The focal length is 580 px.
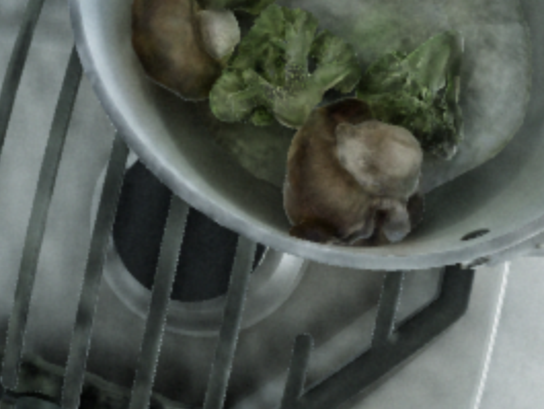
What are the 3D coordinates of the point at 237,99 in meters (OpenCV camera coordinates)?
(-0.013, -0.040, 0.219)

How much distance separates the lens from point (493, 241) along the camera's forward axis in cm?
15.1

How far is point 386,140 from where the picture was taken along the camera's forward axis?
0.211 meters

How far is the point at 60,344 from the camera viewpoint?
0.333 meters

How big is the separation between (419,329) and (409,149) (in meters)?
0.096

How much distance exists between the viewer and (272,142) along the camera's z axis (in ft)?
0.858

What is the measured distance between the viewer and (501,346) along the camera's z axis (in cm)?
30.5

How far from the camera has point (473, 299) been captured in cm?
30.0

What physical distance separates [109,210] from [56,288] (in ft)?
0.318

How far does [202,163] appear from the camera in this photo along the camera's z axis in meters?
0.249

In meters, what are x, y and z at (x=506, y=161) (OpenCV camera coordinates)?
(0.106, -0.018, 0.246)

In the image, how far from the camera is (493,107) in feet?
0.816

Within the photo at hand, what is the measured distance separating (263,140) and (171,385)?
163mm
